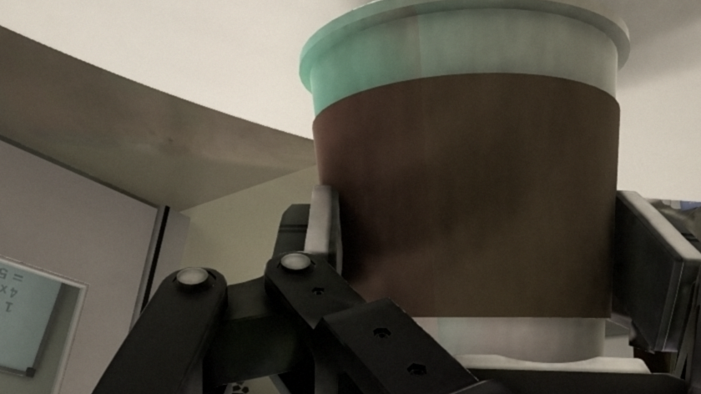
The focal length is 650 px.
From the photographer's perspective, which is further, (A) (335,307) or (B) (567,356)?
(B) (567,356)

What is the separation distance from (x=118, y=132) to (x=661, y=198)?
5.533 ft

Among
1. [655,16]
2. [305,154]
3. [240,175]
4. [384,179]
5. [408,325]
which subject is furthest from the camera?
[240,175]

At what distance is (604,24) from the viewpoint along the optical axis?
0.150 meters

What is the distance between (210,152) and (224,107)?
1.619m

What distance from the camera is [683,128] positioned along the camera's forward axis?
26.4 centimetres

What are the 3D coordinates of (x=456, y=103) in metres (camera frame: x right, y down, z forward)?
(0.022, -0.020, 0.138)

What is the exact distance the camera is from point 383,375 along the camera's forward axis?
3.47 inches

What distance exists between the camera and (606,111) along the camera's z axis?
15.0cm

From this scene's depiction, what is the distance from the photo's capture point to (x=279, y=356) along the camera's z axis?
0.121 metres

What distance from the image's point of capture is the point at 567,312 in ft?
0.456

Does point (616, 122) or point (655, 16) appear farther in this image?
point (655, 16)

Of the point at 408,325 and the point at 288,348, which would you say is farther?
the point at 288,348

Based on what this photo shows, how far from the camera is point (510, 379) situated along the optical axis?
98 millimetres

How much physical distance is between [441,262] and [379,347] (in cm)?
4.7

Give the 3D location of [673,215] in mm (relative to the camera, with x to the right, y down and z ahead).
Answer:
(356, 20, 731)

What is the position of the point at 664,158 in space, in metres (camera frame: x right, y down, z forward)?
(0.135, -0.017, 0.285)

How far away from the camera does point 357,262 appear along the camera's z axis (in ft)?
0.492

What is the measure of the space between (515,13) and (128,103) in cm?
164.9

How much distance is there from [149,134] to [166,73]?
161.6cm

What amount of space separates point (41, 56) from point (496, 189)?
1.598 meters

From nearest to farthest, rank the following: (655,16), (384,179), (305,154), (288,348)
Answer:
(288,348) < (384,179) < (655,16) < (305,154)

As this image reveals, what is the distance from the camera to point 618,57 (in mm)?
167
